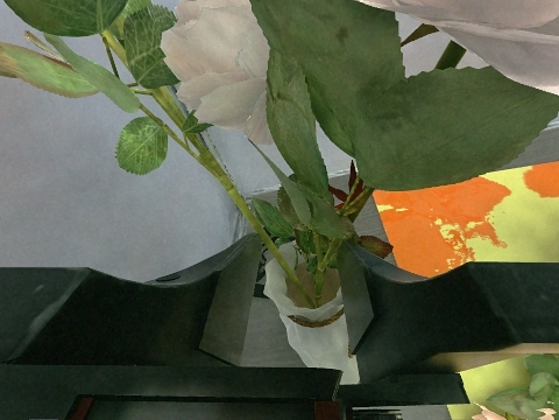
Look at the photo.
In the depth comparison of the spot at (274, 71) and the spot at (124, 163), the closer one is the spot at (274, 71).
The distance between the lens and the spot at (111, 282) is 0.04 m.
Along the camera's viewing axis, the pale pink rose stem at (339, 60) is 0.05 m out.
Measured from the camera, the spot at (492, 393) is 0.23 m away.
The distance from the camera to the spot at (266, 316) is 0.40 m.
Depth-wise, of the spot at (128, 12) and the spot at (485, 307), the nearer is the spot at (485, 307).
